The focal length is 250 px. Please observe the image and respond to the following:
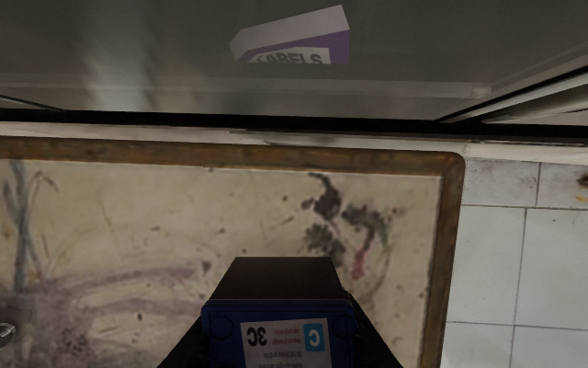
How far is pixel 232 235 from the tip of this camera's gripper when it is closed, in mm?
59

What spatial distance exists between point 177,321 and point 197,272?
0.033 metres

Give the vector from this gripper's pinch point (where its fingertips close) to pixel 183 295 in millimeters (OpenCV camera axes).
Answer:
(-62, 21, 51)

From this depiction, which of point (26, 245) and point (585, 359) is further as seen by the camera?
point (585, 359)

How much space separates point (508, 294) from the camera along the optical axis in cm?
81.5

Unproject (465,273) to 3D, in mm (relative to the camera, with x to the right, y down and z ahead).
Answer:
(552, 289, 817)

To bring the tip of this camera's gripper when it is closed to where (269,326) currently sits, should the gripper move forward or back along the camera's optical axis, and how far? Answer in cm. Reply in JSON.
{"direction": "back", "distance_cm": 2.7}

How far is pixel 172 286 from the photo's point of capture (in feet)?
0.492

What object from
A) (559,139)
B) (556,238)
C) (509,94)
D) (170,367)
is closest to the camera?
(170,367)

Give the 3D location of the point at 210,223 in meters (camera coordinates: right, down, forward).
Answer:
(-0.048, 0.023, 0.146)

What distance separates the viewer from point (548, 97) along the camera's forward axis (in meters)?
0.283

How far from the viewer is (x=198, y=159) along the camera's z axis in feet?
0.471

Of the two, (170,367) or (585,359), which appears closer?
(170,367)

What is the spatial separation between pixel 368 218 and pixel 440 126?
583mm

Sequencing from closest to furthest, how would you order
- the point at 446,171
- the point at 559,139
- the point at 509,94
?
the point at 446,171 < the point at 509,94 < the point at 559,139

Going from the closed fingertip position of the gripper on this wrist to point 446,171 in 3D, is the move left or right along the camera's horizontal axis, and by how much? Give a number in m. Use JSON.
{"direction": "right", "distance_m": 0.087}

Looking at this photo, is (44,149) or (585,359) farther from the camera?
(585,359)

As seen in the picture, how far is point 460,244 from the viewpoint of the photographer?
811 mm

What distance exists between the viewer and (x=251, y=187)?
143mm

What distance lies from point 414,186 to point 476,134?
0.754 m

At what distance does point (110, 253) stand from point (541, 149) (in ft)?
1.649

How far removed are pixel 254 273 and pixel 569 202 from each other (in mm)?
1025

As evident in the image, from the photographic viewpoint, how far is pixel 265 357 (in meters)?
0.072

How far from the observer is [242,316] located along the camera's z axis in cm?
7.2

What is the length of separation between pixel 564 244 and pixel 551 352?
359mm

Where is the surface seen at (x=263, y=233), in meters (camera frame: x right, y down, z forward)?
(-0.018, 0.028, 0.145)

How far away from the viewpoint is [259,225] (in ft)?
0.475
